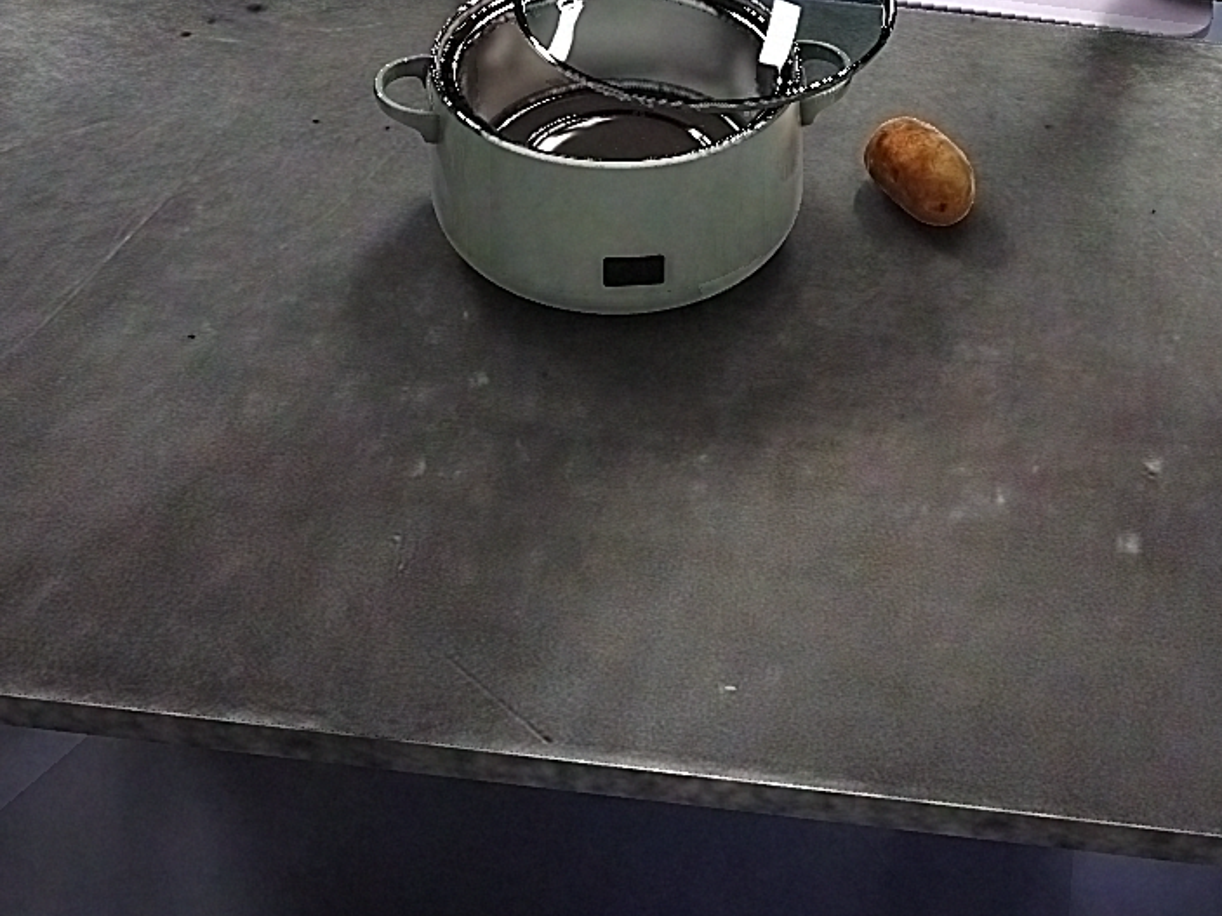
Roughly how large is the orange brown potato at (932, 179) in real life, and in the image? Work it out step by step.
Actual size ~ 8.8 cm
Edges: (876, 129), (967, 211)
Size in the image = sqrt((967 - 876)**2 + (211 - 129)**2) = 122 px
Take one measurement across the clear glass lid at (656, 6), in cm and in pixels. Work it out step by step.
Actual size ~ 23.5 cm
Edges: (513, 6), (896, 6)
Size in the image = 896 - 513 = 383 px
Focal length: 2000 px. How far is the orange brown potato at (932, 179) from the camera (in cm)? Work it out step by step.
Distance = focal length * actual size / size in the image = 2000 * 8.8 / 122 = 144.3 cm
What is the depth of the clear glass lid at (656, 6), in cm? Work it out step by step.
Distance = focal length * actual size / size in the image = 2000 * 23.5 / 383 = 122.7 cm
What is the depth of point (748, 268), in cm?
128.9
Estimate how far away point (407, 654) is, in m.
1.05
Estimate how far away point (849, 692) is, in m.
1.06
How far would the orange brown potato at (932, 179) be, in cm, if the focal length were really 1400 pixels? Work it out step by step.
Distance = focal length * actual size / size in the image = 1400 * 8.8 / 122 = 101.0 cm
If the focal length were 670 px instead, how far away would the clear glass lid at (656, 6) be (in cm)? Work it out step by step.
Distance = focal length * actual size / size in the image = 670 * 23.5 / 383 = 41.1 cm
